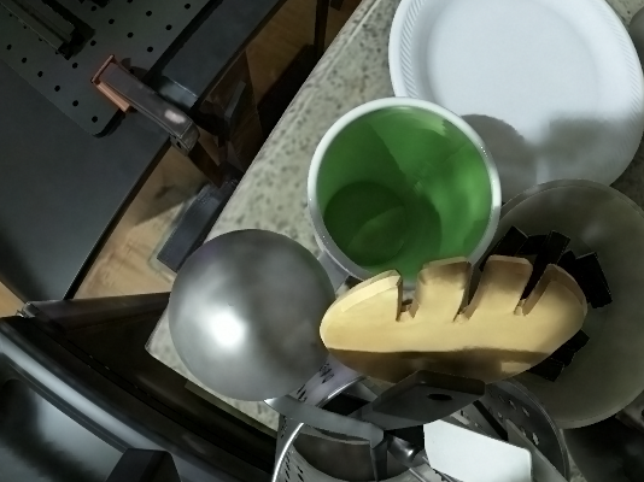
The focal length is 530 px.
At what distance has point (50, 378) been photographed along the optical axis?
293 millimetres

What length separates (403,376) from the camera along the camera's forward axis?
15.7 cm

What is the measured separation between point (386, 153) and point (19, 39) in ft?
1.222

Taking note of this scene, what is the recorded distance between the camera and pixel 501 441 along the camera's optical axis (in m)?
0.180

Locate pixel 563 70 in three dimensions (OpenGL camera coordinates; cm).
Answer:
(19.4, 13.9, -38.6)

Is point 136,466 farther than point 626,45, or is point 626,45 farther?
point 626,45

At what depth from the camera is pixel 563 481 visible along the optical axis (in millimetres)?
153

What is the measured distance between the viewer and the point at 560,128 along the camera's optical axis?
0.382 meters

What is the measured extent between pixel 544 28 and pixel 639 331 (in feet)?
0.838

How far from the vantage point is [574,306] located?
10.1 centimetres

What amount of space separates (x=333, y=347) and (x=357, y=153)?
18.6 centimetres

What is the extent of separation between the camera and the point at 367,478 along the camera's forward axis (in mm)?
355

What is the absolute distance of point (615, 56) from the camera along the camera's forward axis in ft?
1.244

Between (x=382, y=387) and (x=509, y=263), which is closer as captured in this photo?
(x=509, y=263)

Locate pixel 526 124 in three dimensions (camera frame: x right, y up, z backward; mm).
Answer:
(156, 89, -380)

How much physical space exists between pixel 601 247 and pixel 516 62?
161mm

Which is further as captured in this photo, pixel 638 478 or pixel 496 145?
pixel 496 145
